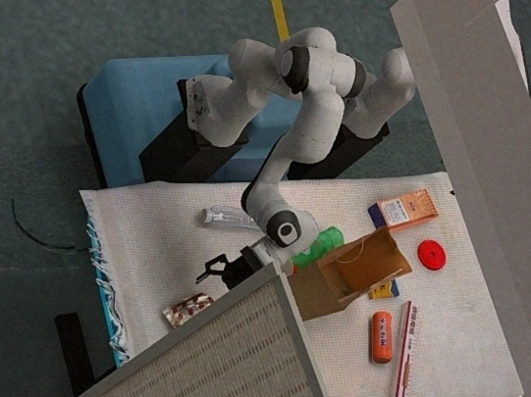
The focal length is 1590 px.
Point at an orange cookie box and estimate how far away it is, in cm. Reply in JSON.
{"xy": [408, 211], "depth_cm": 464.1}
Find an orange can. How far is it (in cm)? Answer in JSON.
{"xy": [379, 330], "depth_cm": 442.2}
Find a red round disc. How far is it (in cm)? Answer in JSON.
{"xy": [434, 262], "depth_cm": 466.0}
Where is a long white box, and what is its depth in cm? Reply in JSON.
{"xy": [410, 317], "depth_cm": 449.9}
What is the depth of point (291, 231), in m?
3.996
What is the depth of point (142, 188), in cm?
431.7
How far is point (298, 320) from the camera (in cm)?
313.3
